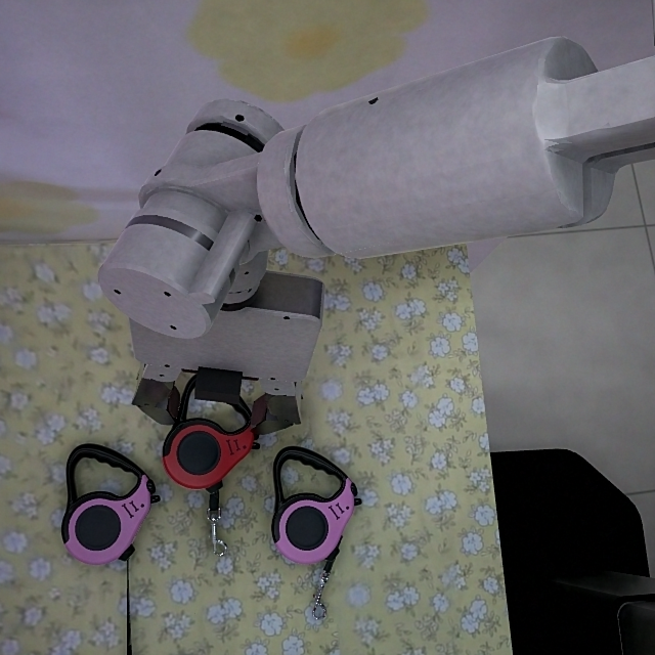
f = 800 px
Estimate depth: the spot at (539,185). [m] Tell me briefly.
The camera is 0.290m from the spot at (539,185).
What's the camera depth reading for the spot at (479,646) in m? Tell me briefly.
Approximately 0.884m.
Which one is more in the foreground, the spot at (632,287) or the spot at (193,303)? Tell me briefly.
the spot at (193,303)
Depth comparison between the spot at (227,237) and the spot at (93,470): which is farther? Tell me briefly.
The spot at (93,470), it's more distant.
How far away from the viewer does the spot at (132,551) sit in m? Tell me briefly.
About 0.838m from the camera.
